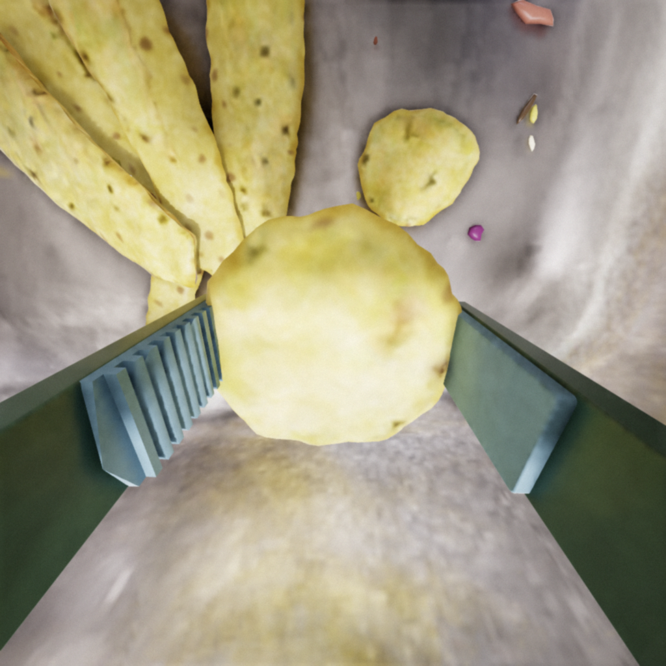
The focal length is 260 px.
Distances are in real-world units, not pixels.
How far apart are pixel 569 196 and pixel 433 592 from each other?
0.231 metres

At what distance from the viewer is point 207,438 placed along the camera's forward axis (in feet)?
0.603

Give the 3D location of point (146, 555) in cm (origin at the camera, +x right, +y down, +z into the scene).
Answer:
(-8.5, 10.1, 11.7)

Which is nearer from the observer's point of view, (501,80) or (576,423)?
(576,423)

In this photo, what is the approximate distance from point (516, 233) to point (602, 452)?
18.8cm

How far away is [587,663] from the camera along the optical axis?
0.082 m

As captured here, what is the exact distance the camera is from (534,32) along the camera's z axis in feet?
0.465

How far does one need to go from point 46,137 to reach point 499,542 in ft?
1.002

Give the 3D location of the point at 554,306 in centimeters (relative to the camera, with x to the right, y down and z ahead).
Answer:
(16.1, -1.9, 18.6)

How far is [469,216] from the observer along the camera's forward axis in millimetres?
173

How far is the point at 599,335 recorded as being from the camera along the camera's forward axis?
0.555 feet

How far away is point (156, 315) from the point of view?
183 millimetres

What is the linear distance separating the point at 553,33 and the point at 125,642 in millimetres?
342

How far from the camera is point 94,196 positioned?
149 millimetres

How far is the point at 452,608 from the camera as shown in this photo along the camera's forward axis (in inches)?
3.78

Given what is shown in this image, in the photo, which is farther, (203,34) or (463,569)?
(203,34)

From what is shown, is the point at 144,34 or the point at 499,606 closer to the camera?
the point at 499,606
